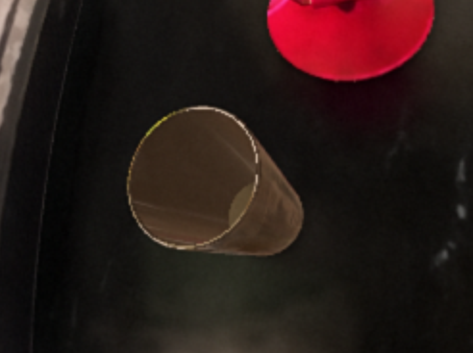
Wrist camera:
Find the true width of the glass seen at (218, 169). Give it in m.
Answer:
0.063 metres.
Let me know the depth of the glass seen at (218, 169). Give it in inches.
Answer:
10.0 inches.
